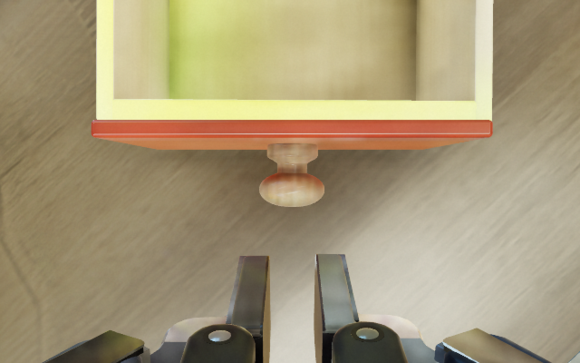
point (434, 339) depth: 267 mm.
depth to point (227, 156): 266 mm.
distance from camera to point (509, 201): 267 mm.
point (395, 75) distance from lens: 250 mm.
